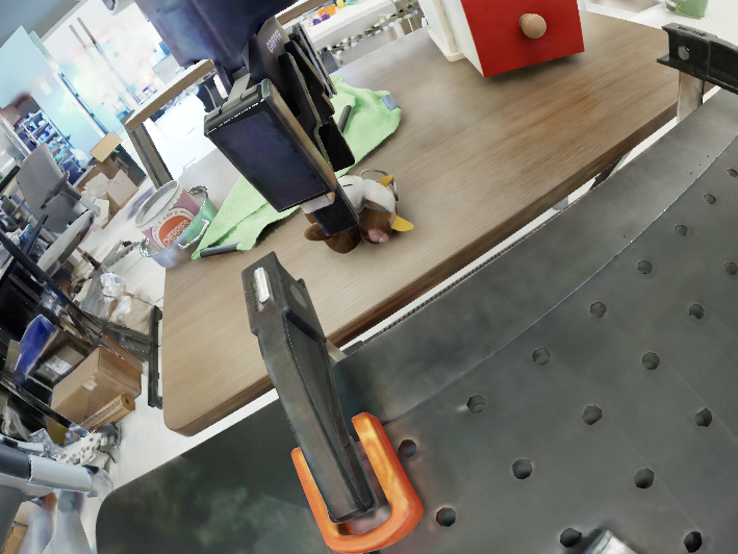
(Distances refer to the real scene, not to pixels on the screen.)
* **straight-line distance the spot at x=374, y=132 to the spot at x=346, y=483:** 0.32 meters
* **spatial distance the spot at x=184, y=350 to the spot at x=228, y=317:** 0.05 meters
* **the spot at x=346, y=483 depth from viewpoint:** 0.09 meters
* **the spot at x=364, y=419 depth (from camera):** 0.11 meters
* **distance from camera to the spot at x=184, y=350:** 0.27 meters
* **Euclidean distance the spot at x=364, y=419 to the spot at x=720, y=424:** 0.11 meters
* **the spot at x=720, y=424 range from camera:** 0.07 meters
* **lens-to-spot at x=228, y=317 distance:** 0.27 meters
